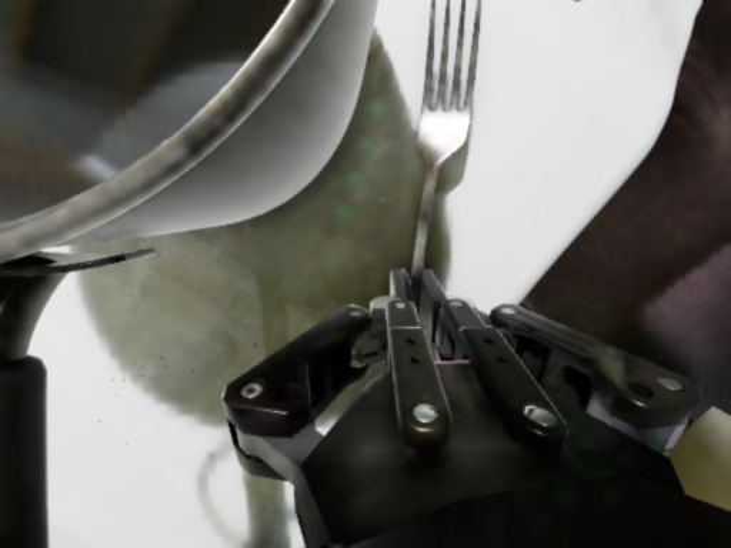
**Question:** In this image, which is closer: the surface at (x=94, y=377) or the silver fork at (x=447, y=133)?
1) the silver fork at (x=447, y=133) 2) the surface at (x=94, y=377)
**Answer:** 1) the silver fork at (x=447, y=133)

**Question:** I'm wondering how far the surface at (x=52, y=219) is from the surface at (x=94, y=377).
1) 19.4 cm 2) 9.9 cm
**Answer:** 1) 19.4 cm

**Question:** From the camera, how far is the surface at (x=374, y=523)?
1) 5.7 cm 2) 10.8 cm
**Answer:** 1) 5.7 cm

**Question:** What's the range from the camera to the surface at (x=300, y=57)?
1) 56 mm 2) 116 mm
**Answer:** 1) 56 mm

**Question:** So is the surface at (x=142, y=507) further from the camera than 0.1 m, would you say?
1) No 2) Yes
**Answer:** 2) Yes

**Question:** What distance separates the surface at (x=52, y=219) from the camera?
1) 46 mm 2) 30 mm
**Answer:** 1) 46 mm

